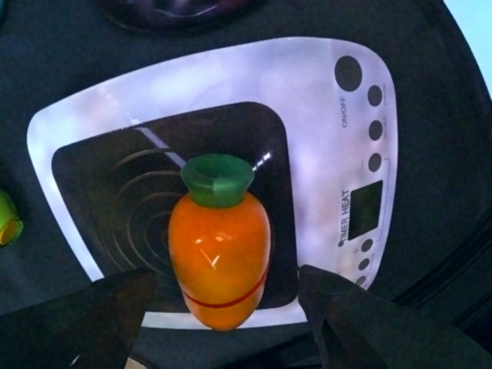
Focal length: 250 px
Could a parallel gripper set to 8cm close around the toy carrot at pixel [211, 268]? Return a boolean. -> true
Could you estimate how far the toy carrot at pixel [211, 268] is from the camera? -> approximately 6.8cm
